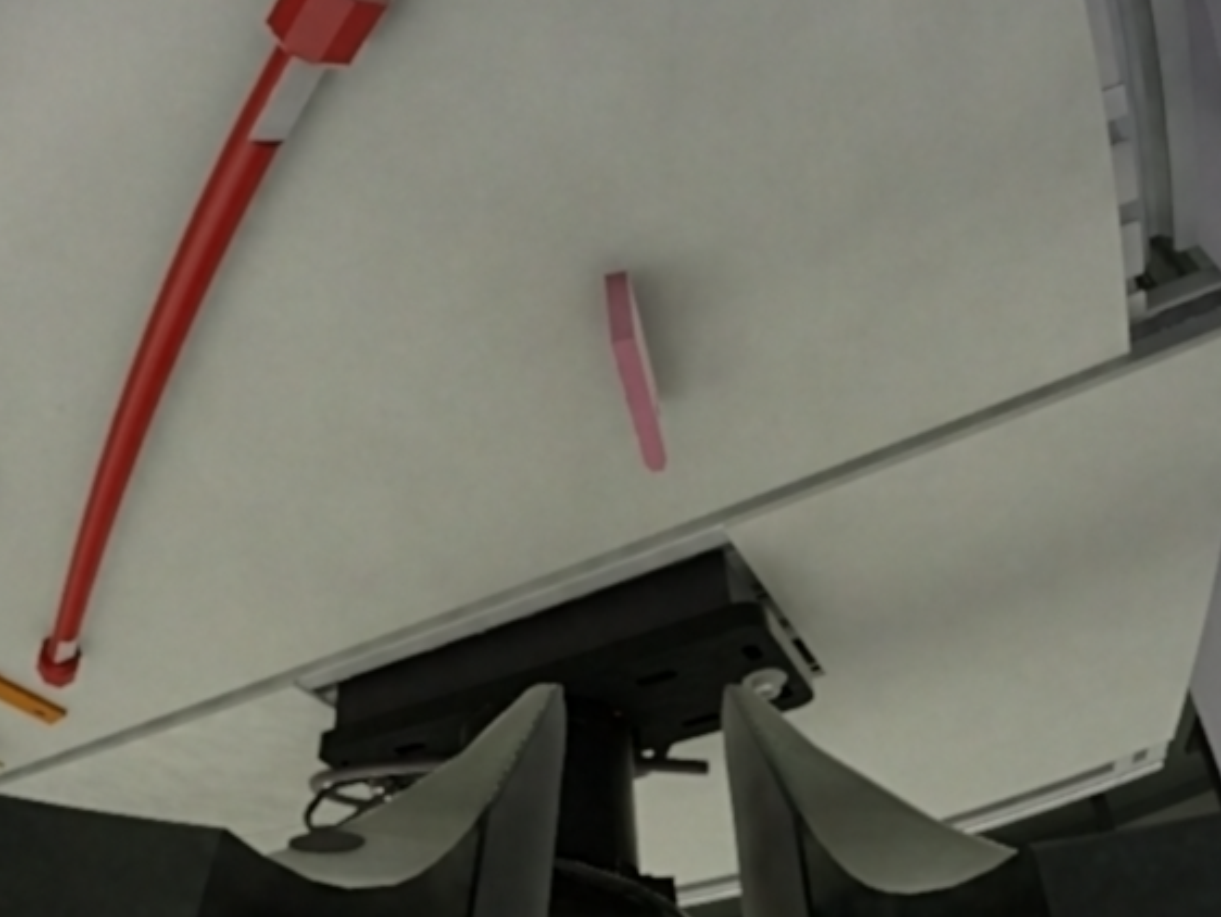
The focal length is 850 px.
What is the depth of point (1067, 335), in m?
0.233
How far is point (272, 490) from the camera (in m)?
0.262
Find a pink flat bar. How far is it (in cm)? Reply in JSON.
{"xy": [631, 363], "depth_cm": 19.6}
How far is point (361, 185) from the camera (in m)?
0.183
